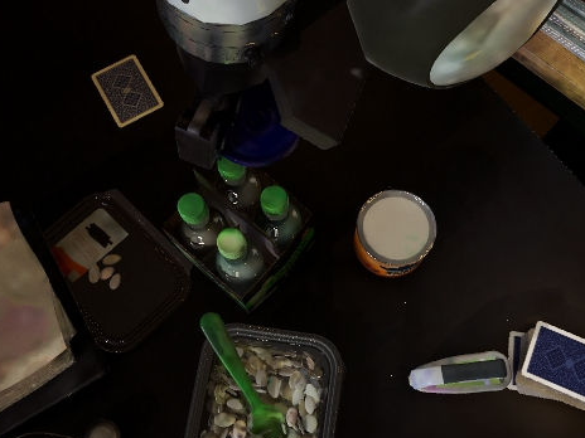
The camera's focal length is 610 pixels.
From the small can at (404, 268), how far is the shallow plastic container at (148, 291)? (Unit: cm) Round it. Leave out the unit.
29
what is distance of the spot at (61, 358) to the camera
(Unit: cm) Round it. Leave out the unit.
63
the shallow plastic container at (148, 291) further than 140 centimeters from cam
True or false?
False.
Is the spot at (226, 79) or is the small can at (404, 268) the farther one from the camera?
small can at (404, 268)
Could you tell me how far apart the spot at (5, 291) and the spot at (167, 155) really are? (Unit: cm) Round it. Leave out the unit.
24
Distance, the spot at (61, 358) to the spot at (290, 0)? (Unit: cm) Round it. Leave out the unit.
45
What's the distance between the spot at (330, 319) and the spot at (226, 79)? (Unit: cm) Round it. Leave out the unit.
35
